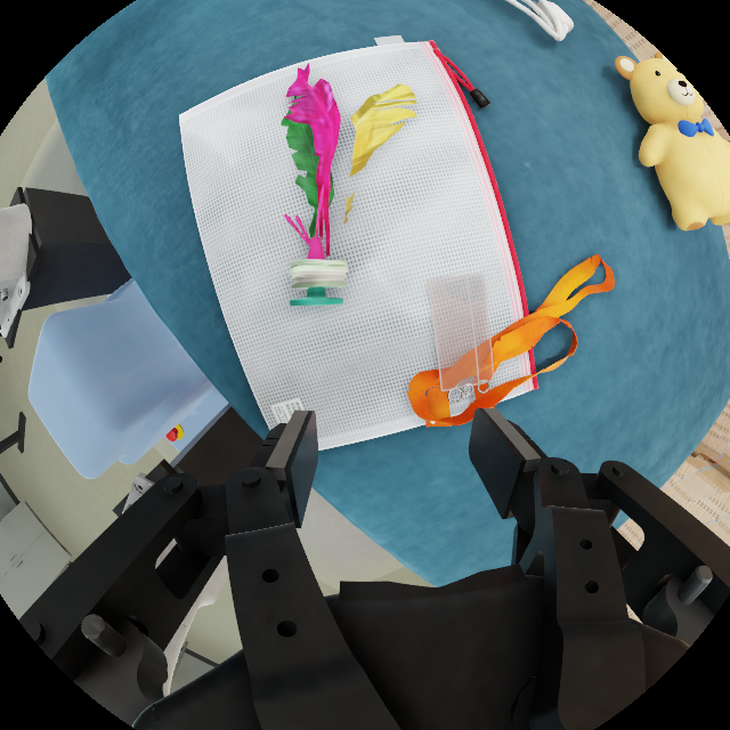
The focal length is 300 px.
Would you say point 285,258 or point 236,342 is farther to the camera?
point 236,342

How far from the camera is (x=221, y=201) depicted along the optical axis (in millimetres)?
194

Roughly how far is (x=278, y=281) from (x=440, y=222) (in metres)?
0.132

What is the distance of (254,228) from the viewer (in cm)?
20.2

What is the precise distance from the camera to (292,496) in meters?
0.070

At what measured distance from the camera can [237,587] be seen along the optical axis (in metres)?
0.030

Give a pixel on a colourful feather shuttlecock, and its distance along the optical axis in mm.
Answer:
(316, 132), 173 mm

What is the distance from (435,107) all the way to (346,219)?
0.129 metres

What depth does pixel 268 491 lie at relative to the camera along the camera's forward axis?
0.189ft

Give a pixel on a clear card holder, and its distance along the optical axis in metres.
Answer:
[465, 301], 0.217 metres

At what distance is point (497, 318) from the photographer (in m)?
0.224

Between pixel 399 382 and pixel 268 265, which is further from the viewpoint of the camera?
pixel 399 382

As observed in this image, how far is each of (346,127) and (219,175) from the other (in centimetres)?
10.8

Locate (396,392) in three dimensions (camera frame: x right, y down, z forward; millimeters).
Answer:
(26, 23, 245)

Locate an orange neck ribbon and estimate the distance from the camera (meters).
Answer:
[423, 405], 0.231 meters

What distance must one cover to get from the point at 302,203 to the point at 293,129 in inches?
2.64

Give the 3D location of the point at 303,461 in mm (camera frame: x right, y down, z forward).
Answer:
(-18, 28, 83)

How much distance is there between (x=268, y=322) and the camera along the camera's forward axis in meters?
0.228

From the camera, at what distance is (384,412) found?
25.0 cm

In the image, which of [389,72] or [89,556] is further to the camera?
[389,72]
